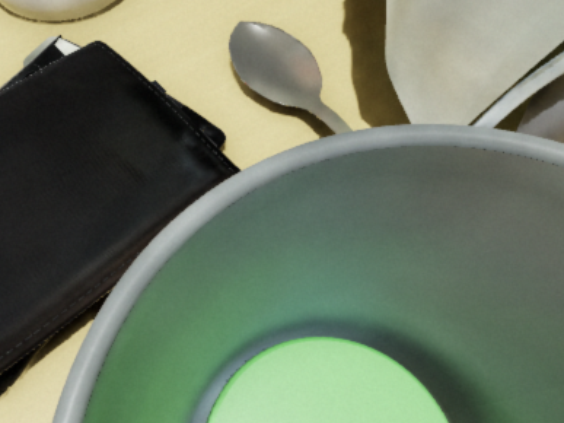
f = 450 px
Prompt: I need the depth offset of the spoon near (x=296, y=86) relative to the spot at (x=410, y=165), please. Measure in millimetres.
Response: around 118 millimetres

Prompt: Check whether the distance from the camera to the black wallet near (x=51, y=196) is below 300 millimetres.
Response: yes

Prompt: Based on this photo, what's the distance between the spot at (x=410, y=165) and the black wallet near (x=51, y=196)? Measure in millimetres.
Response: around 108 millimetres

Prompt: I'd like the distance from the camera to the spot at (x=124, y=162). Measure in millimetres.
Response: around 139 millimetres

